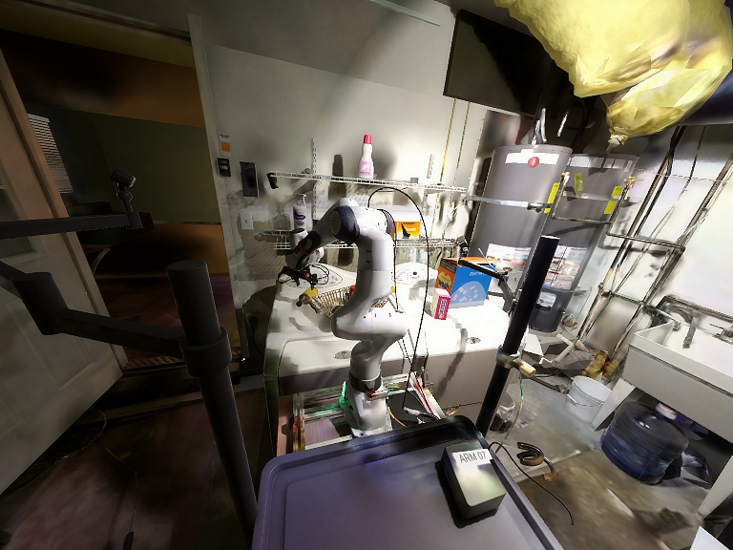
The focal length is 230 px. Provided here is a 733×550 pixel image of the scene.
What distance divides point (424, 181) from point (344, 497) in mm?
1481

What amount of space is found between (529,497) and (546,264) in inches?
63.14

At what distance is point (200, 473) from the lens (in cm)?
126.8

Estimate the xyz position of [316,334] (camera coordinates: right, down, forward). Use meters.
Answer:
(-0.236, 0.281, 1.058)

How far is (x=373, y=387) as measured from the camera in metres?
0.758

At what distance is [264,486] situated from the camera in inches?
19.69

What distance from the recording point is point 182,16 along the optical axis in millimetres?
1063

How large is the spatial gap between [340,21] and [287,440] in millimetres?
2012

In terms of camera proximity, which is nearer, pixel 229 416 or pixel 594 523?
pixel 229 416

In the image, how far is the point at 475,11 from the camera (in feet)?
4.568

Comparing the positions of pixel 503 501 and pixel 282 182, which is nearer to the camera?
pixel 503 501

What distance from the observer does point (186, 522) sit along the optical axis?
1.086 m

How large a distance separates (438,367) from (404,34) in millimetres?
1933

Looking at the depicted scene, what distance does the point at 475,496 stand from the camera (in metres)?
0.482

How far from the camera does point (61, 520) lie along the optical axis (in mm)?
1060

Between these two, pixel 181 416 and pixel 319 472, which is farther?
pixel 181 416

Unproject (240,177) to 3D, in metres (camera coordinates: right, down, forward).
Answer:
(-0.772, -0.597, 1.374)
